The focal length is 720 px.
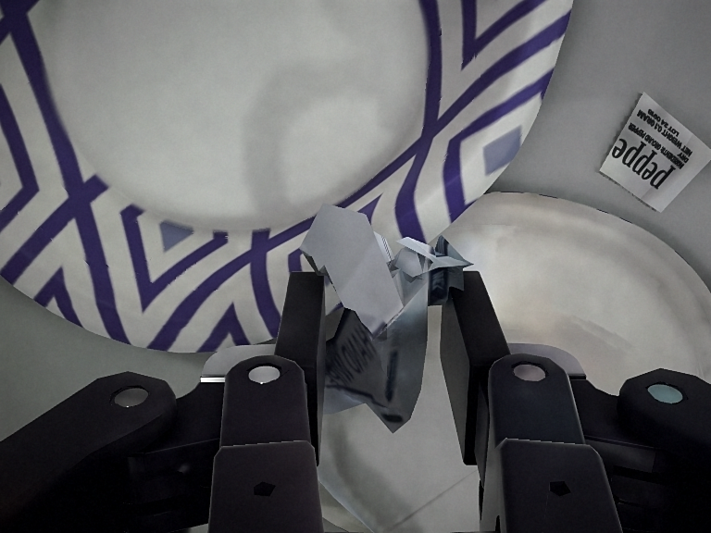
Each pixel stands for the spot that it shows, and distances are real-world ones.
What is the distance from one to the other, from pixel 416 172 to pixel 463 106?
0.021 metres

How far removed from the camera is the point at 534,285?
8.10 inches

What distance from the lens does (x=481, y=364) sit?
0.376ft

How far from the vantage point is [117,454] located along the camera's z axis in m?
0.094

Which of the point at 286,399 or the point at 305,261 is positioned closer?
the point at 286,399

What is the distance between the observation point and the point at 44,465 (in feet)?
0.287

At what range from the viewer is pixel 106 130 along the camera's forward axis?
0.681 ft

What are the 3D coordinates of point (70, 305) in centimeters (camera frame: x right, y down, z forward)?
(-7.9, 1.1, 20.0)

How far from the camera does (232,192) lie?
21.7cm

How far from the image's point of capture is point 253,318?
194mm

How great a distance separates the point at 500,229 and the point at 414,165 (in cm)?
4.6

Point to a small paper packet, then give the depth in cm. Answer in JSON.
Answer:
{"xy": [675, 154], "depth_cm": 21.0}

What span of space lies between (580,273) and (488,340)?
10.5 cm

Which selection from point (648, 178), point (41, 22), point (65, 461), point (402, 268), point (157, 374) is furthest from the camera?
point (157, 374)

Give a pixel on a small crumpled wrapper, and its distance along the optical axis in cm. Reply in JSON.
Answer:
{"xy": [382, 288], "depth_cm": 13.0}

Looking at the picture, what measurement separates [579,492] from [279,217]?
0.154m

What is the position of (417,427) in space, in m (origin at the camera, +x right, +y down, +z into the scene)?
(0.018, 0.047, 0.209)

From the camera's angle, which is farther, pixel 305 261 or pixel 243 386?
pixel 305 261

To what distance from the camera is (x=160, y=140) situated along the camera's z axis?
0.209m
